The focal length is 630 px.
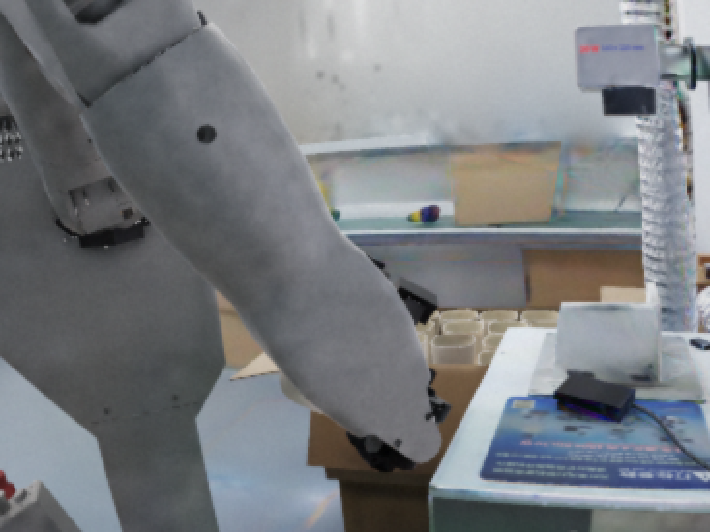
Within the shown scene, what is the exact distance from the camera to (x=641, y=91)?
841 millimetres

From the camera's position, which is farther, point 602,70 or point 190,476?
point 190,476

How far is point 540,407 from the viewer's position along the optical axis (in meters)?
0.861

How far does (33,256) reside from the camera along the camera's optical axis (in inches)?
31.28

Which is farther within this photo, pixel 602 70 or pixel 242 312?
pixel 602 70

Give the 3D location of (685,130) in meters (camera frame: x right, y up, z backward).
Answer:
(0.638, 0.276, -1.100)

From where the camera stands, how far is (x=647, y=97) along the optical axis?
84.3cm

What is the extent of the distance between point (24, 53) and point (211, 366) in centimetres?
59.1

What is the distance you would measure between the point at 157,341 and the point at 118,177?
56.9 cm

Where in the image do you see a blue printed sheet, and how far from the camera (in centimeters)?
(598, 459), 69.3 centimeters

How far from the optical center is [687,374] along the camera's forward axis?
35.64 inches

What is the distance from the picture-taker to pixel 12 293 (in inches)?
31.08

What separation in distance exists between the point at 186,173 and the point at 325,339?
0.135m

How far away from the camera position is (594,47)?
0.850 meters

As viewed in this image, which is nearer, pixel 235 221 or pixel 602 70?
pixel 235 221

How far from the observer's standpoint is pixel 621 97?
0.853 meters

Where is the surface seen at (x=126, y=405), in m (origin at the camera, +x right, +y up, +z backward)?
(-0.335, -0.198, -0.867)

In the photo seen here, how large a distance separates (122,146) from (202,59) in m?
0.063

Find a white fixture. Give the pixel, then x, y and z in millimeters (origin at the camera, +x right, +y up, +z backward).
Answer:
[618, 345], at (406, -117, -912)
